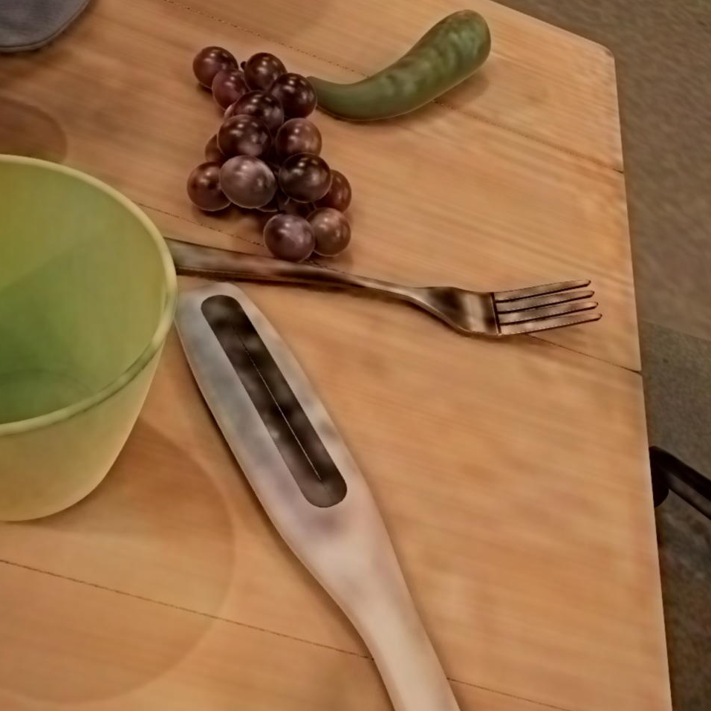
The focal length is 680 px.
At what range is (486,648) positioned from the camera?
221mm

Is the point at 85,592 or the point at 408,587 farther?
the point at 408,587

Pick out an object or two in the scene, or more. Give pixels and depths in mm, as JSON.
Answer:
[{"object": "green vegetable", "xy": [375, 95], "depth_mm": 345}, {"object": "thin utensil", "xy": [475, 305], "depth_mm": 301}, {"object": "dark purple grapes", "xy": [287, 158], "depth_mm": 289}]

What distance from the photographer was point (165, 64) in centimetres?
34.0

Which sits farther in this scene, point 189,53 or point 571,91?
point 571,91

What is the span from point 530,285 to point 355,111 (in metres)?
0.126

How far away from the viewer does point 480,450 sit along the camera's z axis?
0.263m

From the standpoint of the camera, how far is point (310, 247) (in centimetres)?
27.9

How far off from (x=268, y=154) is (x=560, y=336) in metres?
0.155

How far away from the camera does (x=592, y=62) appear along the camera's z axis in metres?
0.471

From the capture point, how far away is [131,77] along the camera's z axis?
0.327 m

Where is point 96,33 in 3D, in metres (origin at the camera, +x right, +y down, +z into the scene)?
(-0.129, -0.161, 0.338)

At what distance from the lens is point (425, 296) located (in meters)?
0.291

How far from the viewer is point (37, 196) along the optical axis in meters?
0.180

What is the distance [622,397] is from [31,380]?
237 mm

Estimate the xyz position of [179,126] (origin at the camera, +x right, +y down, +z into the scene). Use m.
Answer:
(-0.082, -0.107, 0.317)

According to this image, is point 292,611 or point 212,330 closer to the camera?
point 292,611

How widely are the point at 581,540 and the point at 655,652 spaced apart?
0.142 feet
